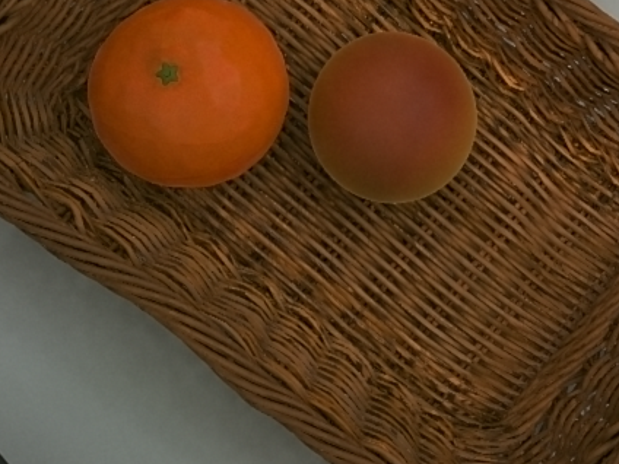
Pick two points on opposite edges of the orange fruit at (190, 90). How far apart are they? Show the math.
True span ~ 7.2 cm
Endpoints: (87, 90), (288, 90)
Span in the image = 288 - 87 = 201 px
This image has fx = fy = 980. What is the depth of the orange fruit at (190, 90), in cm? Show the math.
Depth = focal length * true span / span in the image = 980 * 7.2 / 201 = 35.1 cm
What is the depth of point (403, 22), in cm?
42.0
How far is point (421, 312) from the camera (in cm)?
41.6
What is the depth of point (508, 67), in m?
0.413
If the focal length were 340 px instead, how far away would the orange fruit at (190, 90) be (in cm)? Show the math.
Depth = focal length * true span / span in the image = 340 * 7.2 / 201 = 12.2 cm
